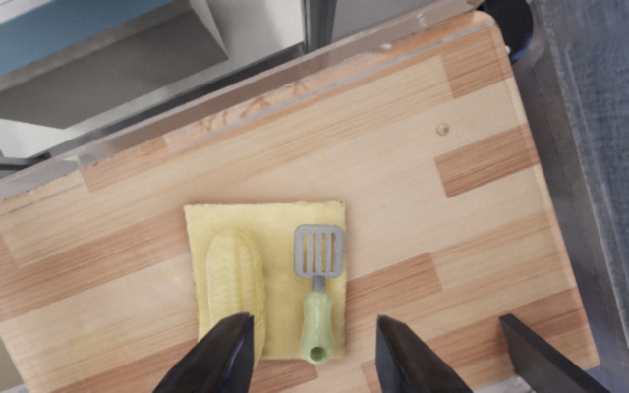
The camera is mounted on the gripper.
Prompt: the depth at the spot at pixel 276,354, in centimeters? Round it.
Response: 18 cm

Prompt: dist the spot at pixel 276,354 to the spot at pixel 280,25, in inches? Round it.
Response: 21 in

